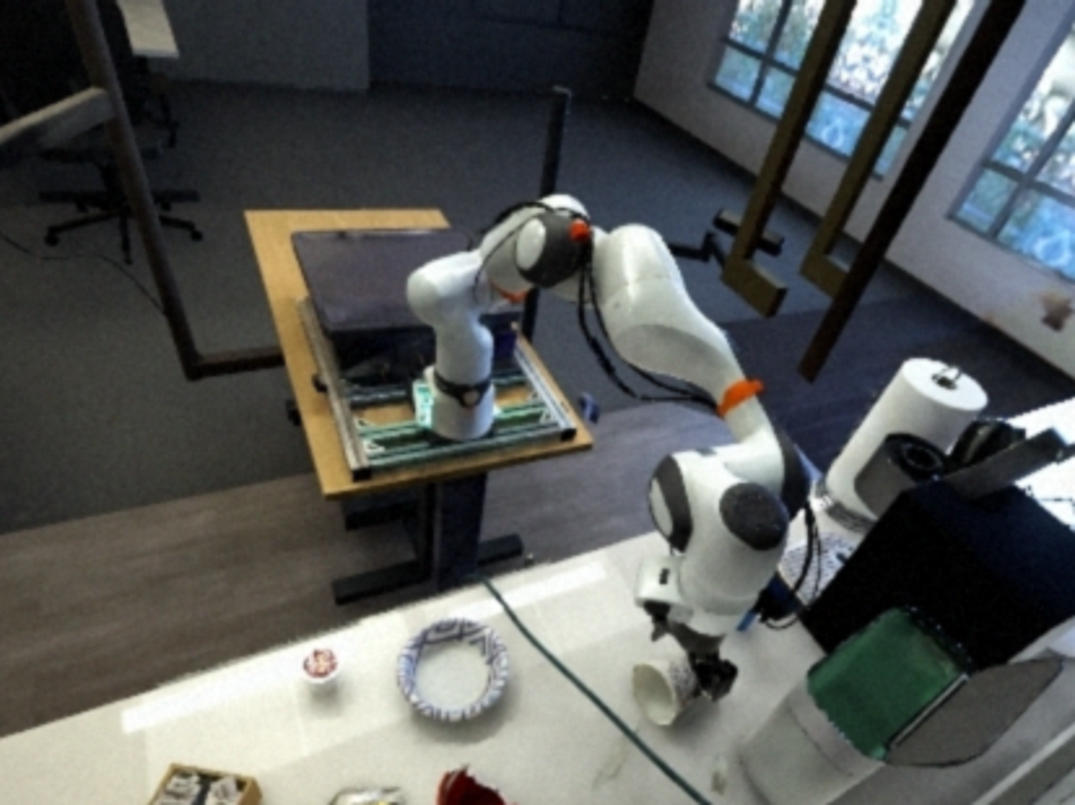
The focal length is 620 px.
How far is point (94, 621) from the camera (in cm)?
168.5
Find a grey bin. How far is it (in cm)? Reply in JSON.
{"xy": [907, 710], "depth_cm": 87.0}
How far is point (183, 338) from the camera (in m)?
1.366
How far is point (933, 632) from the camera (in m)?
0.820
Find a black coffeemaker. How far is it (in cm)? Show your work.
Location: (946, 510)
Edges: (961, 648), (989, 416)
Apparent span = √((989 - 961)² + (648 - 416)²) = 234 px
Real span ≈ 31.3 cm
Distance from the camera = focal length · real span / apparent span = 620 · 31.3 / 234 = 82.9 cm
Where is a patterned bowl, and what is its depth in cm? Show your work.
Location: (429, 679)
Edges: (402, 695), (503, 644)
Apparent span = √((503 - 402)² + (695 - 644)²) = 113 px
Real span ≈ 14.8 cm
Distance from the camera = focal length · real span / apparent span = 620 · 14.8 / 113 = 81.2 cm
